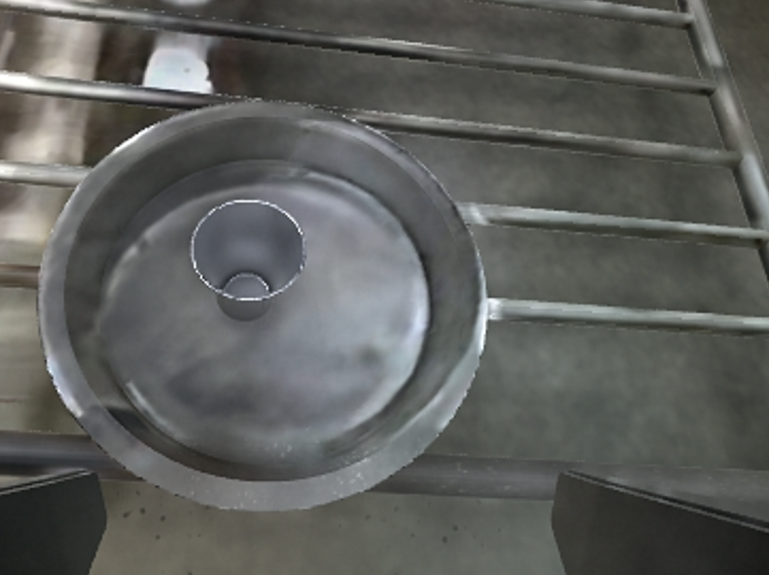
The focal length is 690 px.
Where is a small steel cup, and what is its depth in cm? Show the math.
Pixel: (237, 248)
Endpoints: (207, 283), (297, 224)
Size in the image = √((297 − 207)² + (283 − 224)²) = 108 px
Physical size ≈ 6.1 cm
Distance = focal length × physical size / size in the image = 690 × 6.1 / 108 = 39.0 cm
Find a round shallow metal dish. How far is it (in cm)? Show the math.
Pixel: (165, 403)
Endpoints: (36, 305), (487, 305)
Size in the image = 487 − 36 = 451 px
Physical size ≈ 26.6 cm
Distance = focal length × physical size / size in the image = 690 × 26.6 / 451 = 40.7 cm
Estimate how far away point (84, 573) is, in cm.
10.4
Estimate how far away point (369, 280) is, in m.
0.467
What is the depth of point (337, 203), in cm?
49.3
